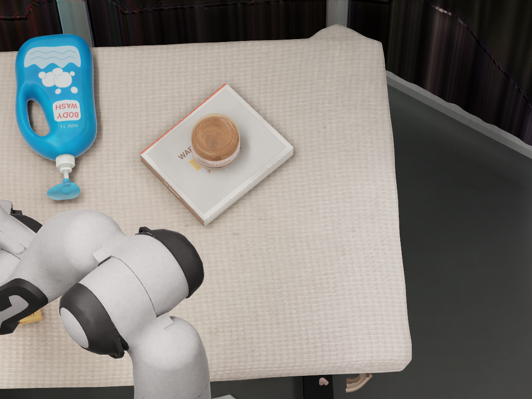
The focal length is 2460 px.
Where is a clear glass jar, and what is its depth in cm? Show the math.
Pixel: (218, 140)
Edges: (215, 113), (215, 167)
Size in pixels = 167 - 113 = 54 px
Actual size ~ 9.1 cm
Depth = focal length * actual size / size in pixels = 2460 * 9.1 / 54 = 414.6 cm
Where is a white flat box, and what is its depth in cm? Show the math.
Pixel: (248, 167)
Edges: (170, 191), (261, 116)
Size in pixels = sqrt((261 - 170)**2 + (191 - 116)**2) = 118 px
Actual size ~ 20.7 cm
Depth = focal length * actual size / size in pixels = 2460 * 20.7 / 118 = 431.5 cm
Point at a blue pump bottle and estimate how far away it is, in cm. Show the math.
Pixel: (41, 67)
Edges: (15, 100), (94, 95)
Size in pixels = sqrt((94 - 15)**2 + (100 - 95)**2) = 79 px
Actual size ~ 13.5 cm
Depth = focal length * actual size / size in pixels = 2460 * 13.5 / 79 = 420.4 cm
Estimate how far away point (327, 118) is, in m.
4.260
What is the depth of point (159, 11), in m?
4.714
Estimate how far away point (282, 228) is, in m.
4.187
